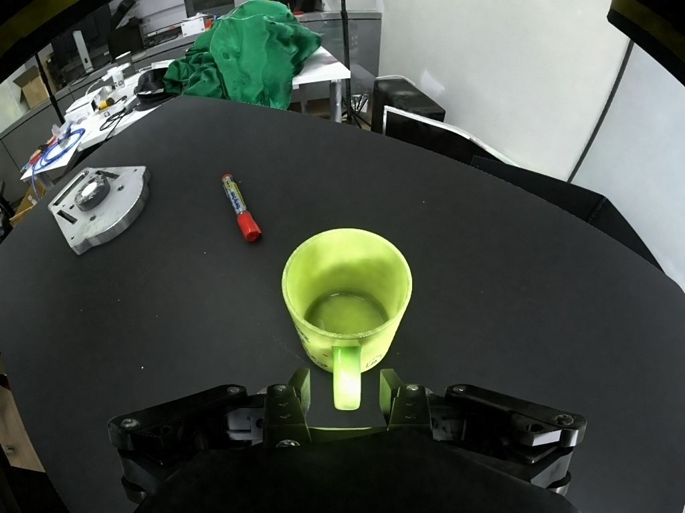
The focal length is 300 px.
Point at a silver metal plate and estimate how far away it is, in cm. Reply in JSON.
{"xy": [118, 200], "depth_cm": 36.4}
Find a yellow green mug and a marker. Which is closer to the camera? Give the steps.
Yellow green mug: pixel (344, 277), depth ≈ 26.5 cm
Marker: pixel (230, 184), depth ≈ 37.1 cm
Comparison: 26.5 < 37.1
Closer to the camera: yellow green mug
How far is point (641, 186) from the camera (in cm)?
47.8
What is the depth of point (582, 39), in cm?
47.9
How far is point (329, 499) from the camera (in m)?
0.018
